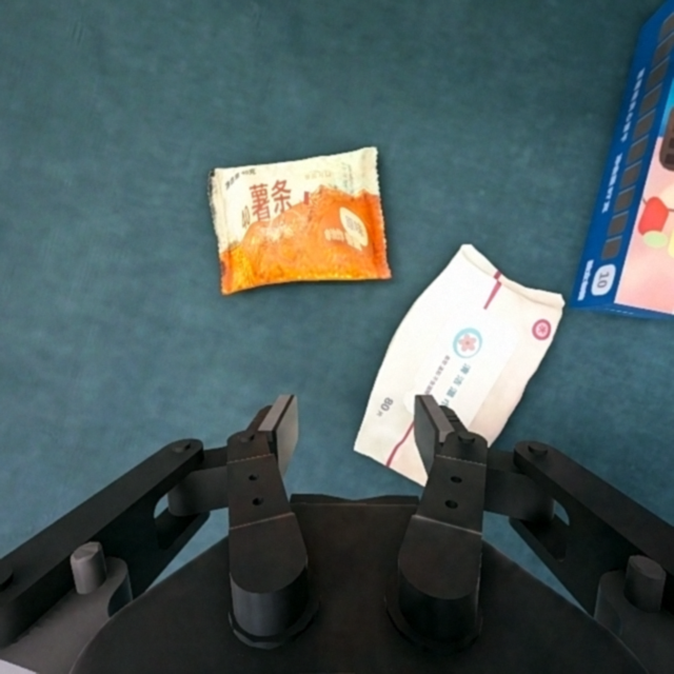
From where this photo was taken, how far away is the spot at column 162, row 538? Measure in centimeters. 9.5
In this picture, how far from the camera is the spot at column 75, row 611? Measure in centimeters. 6.3
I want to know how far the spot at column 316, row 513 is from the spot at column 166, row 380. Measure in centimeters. 26.0
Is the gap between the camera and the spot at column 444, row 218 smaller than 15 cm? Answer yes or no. No.
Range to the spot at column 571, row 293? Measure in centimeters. 26.9
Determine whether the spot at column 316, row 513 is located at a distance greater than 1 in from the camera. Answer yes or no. Yes.
